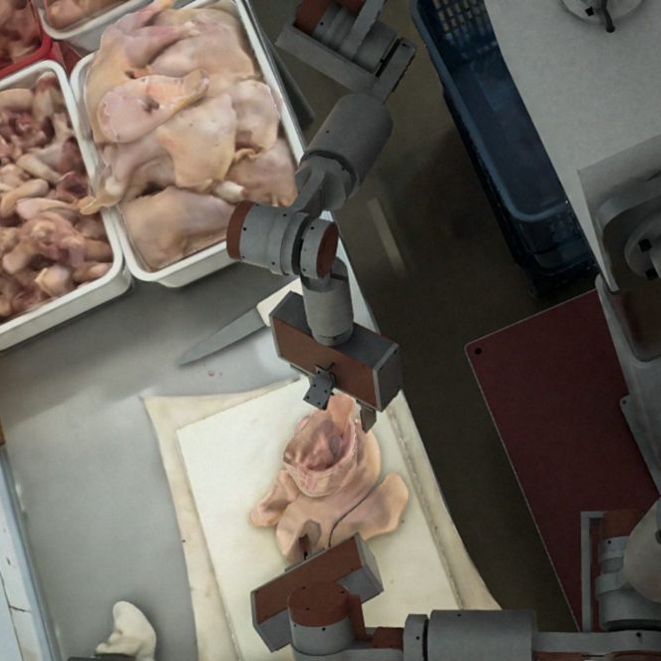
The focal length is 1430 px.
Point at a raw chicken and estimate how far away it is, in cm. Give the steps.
Position in the image: (366, 519)
Endpoints: (359, 504), (386, 532)
Apparent size = √((386 - 359)² + (532 - 504)²) = 39 px
True size ≈ 4.9 cm
Depth = focal length × true size / apparent size = 1430 × 4.9 / 39 = 179.7 cm
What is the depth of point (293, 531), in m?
1.803
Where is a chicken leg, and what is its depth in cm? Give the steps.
Position in the image: (153, 206)
Endpoints: (147, 169), (189, 250)
Apparent size = √((189 - 147)² + (250 - 169)²) = 91 px
True size ≈ 12.0 cm
Depth = focal length × true size / apparent size = 1430 × 12.0 / 91 = 188.6 cm
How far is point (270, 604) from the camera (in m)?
1.666
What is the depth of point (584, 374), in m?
2.371
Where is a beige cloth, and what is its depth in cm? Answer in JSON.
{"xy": [198, 563], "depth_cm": 185.6}
